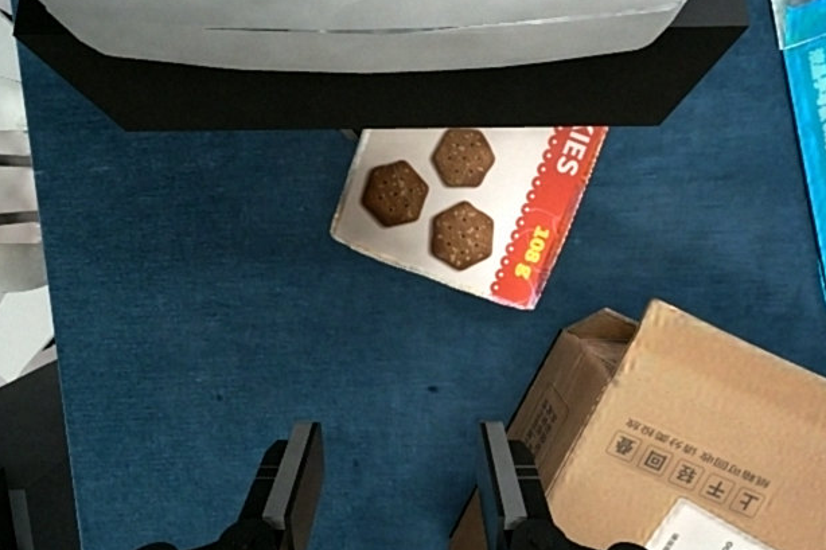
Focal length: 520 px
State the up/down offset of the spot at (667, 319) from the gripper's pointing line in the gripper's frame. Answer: Up: 1.1 cm.
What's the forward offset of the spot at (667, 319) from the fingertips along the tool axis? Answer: Around 6.7 cm.
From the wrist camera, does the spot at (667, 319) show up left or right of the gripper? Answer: Right.
